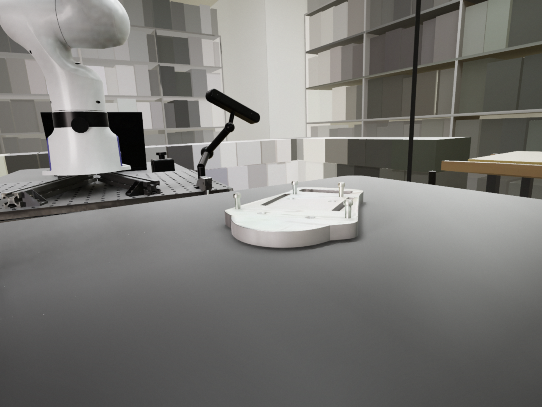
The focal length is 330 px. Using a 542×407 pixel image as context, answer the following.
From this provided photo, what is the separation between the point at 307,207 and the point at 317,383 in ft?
1.027

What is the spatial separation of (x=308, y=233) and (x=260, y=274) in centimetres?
9.0

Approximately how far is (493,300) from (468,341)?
66 millimetres

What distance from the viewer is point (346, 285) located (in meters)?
0.282

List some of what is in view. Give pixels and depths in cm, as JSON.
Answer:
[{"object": "metal plate", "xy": [313, 223], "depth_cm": 39.8}]

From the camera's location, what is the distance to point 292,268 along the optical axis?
1.055 feet

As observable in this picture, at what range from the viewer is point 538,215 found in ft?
1.533

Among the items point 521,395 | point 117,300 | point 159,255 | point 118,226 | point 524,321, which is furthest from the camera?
point 118,226

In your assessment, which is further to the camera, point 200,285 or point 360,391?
point 200,285

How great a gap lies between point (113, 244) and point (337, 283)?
281mm

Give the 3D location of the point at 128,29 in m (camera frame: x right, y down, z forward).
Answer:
(-0.321, -0.392, 0.747)

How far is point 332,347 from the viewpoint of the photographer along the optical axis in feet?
0.668

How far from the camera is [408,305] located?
247 millimetres

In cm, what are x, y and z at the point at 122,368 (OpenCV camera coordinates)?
(-8.6, 9.6, 19.3)

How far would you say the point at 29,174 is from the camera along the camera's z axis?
139.6cm

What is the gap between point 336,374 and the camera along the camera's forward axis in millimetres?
182

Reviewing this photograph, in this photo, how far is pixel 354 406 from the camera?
6.32 inches

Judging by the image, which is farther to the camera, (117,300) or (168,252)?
(168,252)
